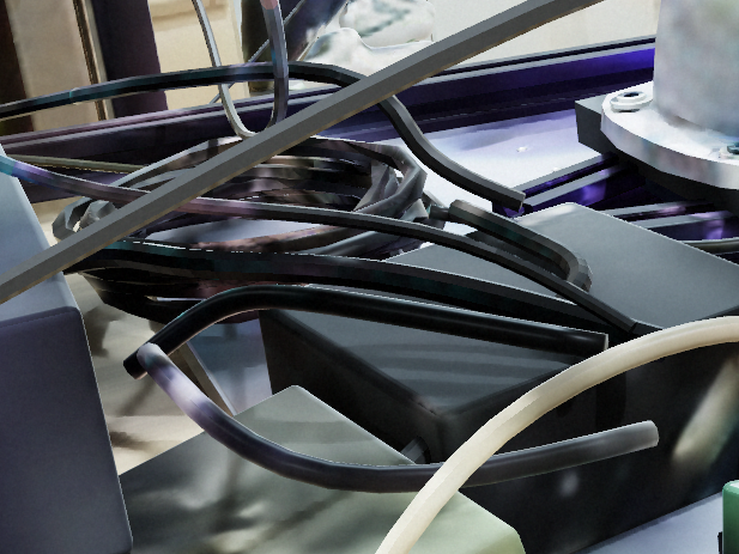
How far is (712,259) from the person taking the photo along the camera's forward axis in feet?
1.463

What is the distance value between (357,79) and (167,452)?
0.482 ft

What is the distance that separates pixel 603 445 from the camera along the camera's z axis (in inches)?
13.40

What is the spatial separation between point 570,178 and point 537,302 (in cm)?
22.4

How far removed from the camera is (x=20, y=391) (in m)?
0.351

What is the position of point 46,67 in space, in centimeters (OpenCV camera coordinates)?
(-46.6, -30.2, 229.1)

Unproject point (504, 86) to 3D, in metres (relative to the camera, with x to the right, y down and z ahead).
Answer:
(0.067, -0.095, 0.791)

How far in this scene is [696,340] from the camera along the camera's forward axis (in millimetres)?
250

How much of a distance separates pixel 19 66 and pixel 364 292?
75.38 inches

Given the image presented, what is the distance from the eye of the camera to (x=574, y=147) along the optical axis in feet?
2.417

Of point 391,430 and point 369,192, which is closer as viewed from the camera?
point 391,430

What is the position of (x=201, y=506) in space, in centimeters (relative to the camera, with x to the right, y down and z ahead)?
(-4.1, 5.6, 38.4)

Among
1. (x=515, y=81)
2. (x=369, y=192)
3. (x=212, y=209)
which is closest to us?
(x=212, y=209)

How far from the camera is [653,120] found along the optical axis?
1.972 ft

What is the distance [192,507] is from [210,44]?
14.32 inches

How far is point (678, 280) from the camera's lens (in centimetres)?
43.4

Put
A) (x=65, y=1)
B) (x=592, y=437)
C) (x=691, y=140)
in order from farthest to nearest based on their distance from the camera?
(x=65, y=1) → (x=691, y=140) → (x=592, y=437)

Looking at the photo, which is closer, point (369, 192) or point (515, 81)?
point (369, 192)

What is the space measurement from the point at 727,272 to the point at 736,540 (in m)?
0.118

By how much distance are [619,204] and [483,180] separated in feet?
0.479

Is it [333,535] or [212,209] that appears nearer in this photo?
[333,535]

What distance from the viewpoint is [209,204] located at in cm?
38.1

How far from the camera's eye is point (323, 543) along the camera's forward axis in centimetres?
35.3
